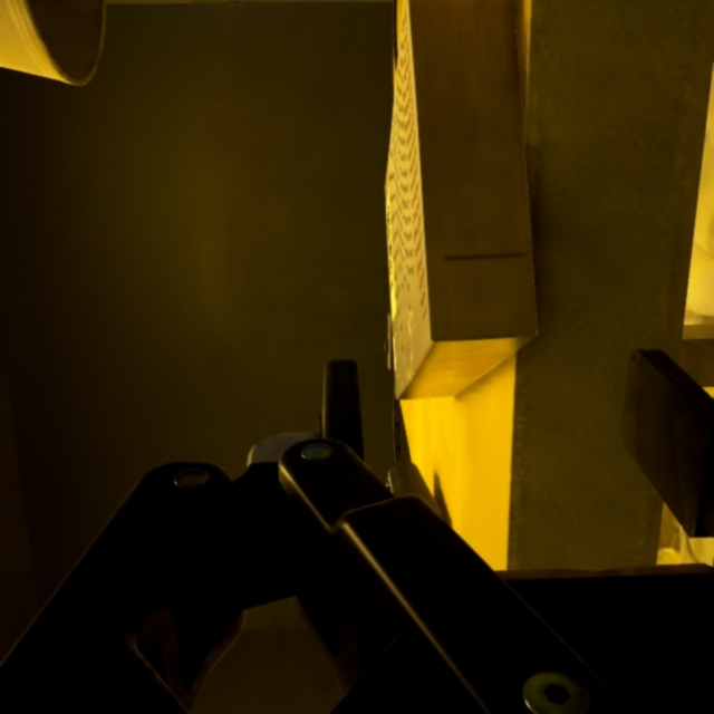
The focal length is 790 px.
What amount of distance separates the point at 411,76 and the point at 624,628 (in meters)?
0.173

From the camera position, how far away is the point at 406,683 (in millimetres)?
81

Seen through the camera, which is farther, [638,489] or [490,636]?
[638,489]

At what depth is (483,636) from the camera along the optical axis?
77mm

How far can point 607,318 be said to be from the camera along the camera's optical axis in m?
0.228

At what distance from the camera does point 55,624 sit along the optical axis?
86 mm

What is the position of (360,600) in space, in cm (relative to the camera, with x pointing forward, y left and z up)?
(9.7, 0.0, -3.0)

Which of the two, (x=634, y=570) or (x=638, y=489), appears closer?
(x=634, y=570)

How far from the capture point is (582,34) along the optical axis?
0.666 ft

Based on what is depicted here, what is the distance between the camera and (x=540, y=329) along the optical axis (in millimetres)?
228

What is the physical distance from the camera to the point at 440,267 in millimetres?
205

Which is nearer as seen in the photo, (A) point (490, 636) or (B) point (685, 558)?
(A) point (490, 636)

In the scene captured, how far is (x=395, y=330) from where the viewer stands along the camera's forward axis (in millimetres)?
353

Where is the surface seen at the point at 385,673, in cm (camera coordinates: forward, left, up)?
(8.2, -0.3, -3.3)

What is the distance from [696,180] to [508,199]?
0.054 m

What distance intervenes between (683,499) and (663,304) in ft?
0.331

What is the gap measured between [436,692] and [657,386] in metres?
0.090

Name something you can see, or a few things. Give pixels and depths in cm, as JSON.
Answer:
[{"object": "book", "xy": [457, 133], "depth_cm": 21.1}]
